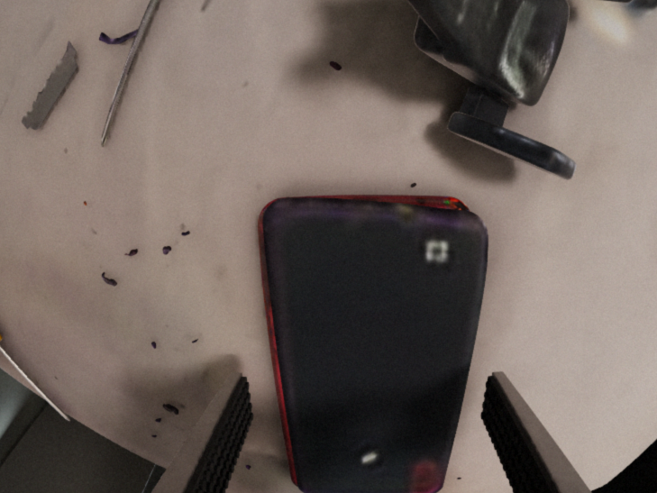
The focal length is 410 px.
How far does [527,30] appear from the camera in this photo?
10.1 centimetres

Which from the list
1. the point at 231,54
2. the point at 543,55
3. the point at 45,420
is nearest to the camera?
the point at 543,55

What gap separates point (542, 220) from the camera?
0.150 m

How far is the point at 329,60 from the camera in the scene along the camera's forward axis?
13.7 cm

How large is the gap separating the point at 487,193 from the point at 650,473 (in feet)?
2.550

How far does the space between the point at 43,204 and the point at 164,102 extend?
8.1 cm

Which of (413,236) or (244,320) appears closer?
(413,236)

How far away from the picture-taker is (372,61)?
0.136 metres

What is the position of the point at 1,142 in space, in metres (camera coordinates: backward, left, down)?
(-0.154, 0.159, -0.053)

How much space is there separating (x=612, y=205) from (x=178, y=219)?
0.592ft

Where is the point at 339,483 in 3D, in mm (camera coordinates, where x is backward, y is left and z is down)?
(-197, -4, 127)

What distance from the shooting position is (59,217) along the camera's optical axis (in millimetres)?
165

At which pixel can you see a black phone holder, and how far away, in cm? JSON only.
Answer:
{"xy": [479, 26], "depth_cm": 8.8}

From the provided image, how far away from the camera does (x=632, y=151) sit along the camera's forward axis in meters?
0.136

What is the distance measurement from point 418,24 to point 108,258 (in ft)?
0.512

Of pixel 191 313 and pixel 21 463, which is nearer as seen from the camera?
pixel 191 313

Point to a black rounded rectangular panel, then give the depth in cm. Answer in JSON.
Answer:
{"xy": [387, 376], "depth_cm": 16.7}

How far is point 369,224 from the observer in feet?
0.472

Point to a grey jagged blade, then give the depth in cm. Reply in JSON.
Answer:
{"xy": [55, 88], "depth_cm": 14.2}

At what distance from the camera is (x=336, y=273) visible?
0.497 ft
